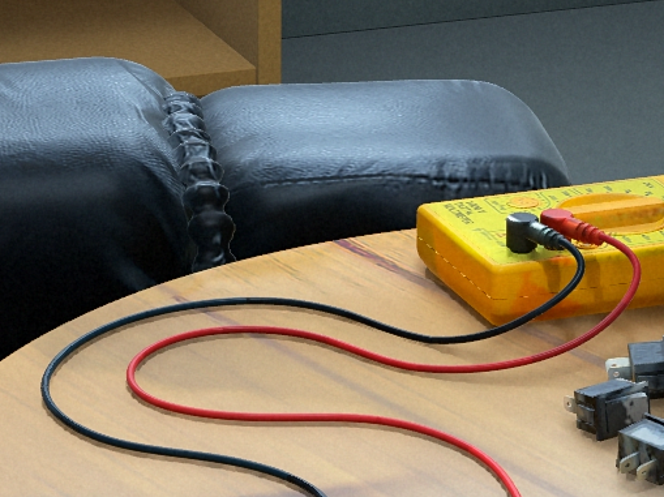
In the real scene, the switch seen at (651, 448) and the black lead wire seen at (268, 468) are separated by 114 millimetres, point to point.
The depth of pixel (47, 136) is 1242 millimetres.
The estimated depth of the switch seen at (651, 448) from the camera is 1016 millimetres.
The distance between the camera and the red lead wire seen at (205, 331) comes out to 1129 millimetres.
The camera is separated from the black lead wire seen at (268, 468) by 1023 millimetres.
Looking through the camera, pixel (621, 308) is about 1105 millimetres away.
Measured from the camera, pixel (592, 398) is 1050 millimetres away.
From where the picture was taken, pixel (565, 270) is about 1137 millimetres away.
